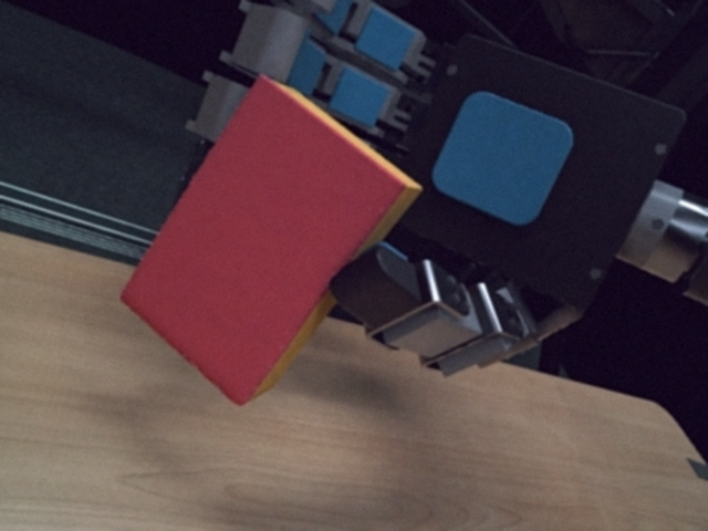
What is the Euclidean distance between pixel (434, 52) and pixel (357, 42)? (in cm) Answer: 5.0 centimeters
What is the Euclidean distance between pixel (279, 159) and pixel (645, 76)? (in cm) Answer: 69.2 centimeters
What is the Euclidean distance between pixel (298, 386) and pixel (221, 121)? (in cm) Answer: 17.5 centimeters
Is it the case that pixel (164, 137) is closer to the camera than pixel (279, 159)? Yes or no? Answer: no
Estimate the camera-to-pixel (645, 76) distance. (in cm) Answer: Depth: 77.2 centimeters.
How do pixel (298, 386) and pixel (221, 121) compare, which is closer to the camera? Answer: Pixel (221, 121), it seems.
